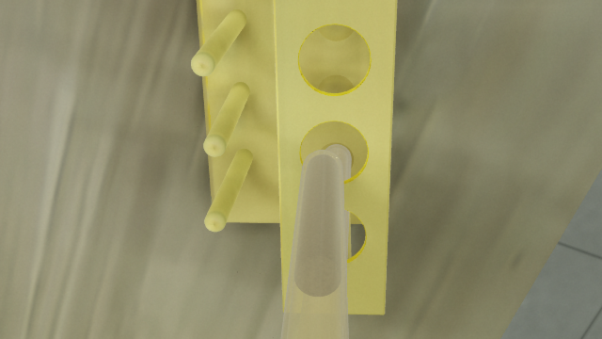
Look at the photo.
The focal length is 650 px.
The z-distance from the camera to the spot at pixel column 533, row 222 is 32.1 centimeters.
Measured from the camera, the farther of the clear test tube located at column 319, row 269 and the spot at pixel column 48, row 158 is the spot at pixel column 48, row 158.
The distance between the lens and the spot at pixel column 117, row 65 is 30.2 centimeters.
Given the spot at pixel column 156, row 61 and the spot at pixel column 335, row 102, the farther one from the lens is the spot at pixel column 156, row 61.
